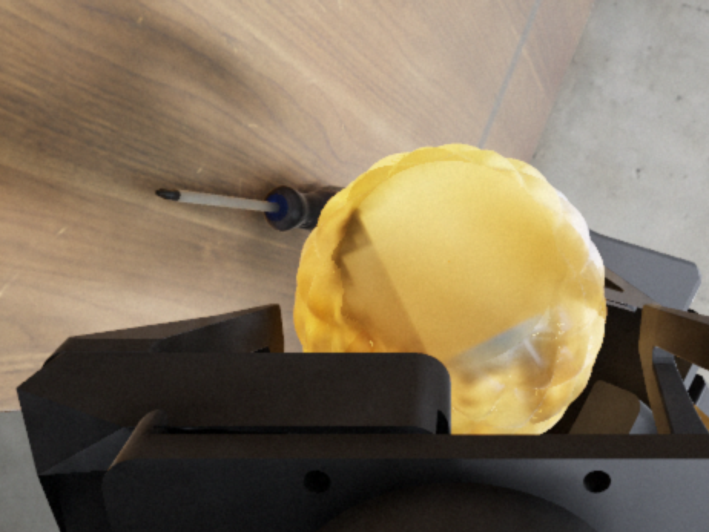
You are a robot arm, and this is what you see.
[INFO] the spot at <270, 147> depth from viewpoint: 18.5 inches
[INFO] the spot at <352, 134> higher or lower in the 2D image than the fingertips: higher
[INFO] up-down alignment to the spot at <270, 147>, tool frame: down: 0.8 inches
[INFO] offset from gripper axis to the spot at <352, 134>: left: 3.2 inches; down: 1.3 inches
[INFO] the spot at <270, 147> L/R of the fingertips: left
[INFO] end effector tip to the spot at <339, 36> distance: 13.3 inches
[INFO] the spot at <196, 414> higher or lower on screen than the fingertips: lower
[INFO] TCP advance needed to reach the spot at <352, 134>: 14.2 inches
